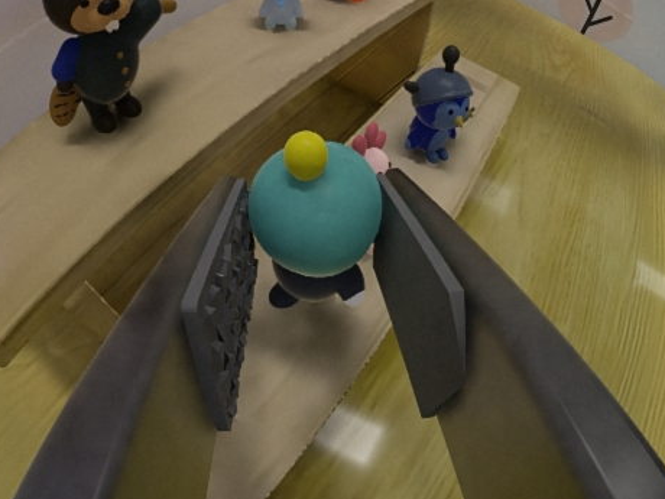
find the forward offset of the blue figurine at pixel 438,104 from the fingertips along the tool axis
Roughly is fine.
Answer: Roughly 0.08 meters.
The gripper should point straight at the dark figurine at pixel 94,65. How far must it move in each in-plane direction? Roughly is fine.
Answer: Left: 0.06 meters, up: 0.04 meters.
Relative to my fingertips, how far to the side is the blue figurine at pixel 438,104? Roughly is fine.
Answer: Right: 0.06 meters.
How far past the fingertips, in the pointing direction, is the dark figurine at pixel 94,65? Roughly is fine.
Answer: Roughly 0.01 meters.
